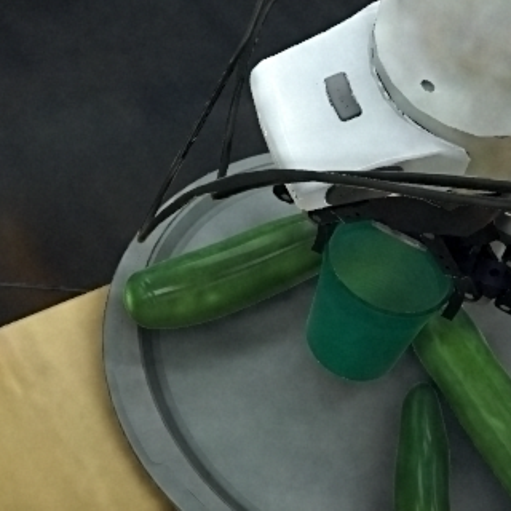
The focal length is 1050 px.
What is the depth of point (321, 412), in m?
0.630
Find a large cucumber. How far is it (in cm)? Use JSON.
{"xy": [237, 262], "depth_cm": 64.3}
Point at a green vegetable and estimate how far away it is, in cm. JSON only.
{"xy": [423, 446], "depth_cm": 58.9}
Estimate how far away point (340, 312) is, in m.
0.582
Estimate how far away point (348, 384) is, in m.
0.647
